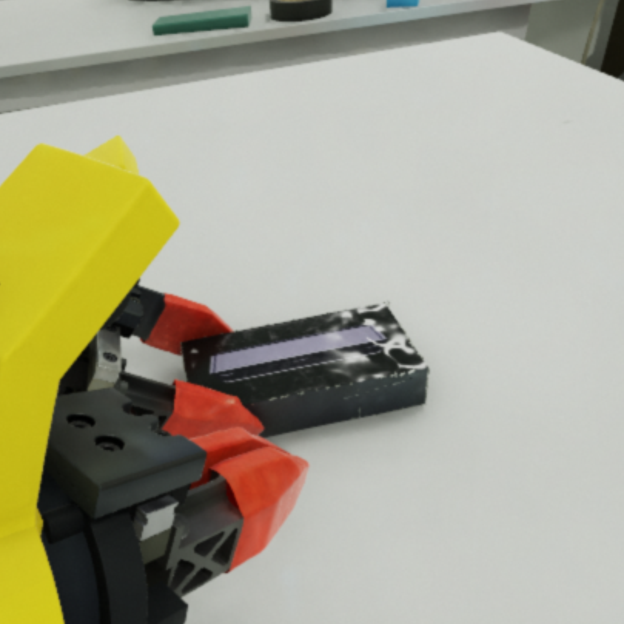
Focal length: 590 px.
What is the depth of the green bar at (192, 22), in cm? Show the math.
Actual size ≈ 14.2 cm
Opposite edges: (152, 27), (251, 16)
Size in pixels = √((251 - 152)² + (27 - 16)²) = 100 px
Distance from the camera = focal length · actual size / size in pixels = 590 · 14.2 / 100 = 83.8 cm
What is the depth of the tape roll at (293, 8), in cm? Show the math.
Actual size ≈ 8.9 cm
Opposite edges: (269, 5), (332, 5)
Size in pixels = 332 - 269 = 63 px
Distance from the camera = focal length · actual size / size in pixels = 590 · 8.9 / 63 = 83.3 cm
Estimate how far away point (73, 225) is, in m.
0.09
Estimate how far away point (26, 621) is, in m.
0.09
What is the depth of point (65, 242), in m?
0.09
